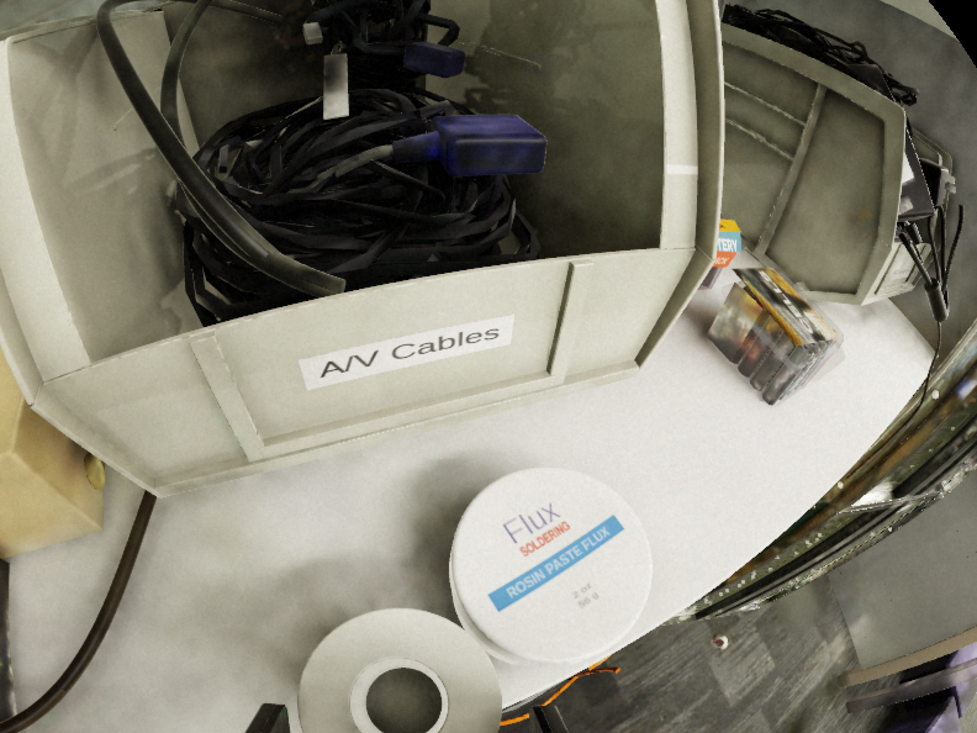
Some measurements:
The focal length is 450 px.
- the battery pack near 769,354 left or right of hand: right
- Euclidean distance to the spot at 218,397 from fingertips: 4 inches
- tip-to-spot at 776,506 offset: 7 inches right, 2 inches up, 3 inches forward
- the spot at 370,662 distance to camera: 4 inches
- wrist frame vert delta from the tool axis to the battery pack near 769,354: 5 inches up
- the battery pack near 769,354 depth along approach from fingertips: 3 inches
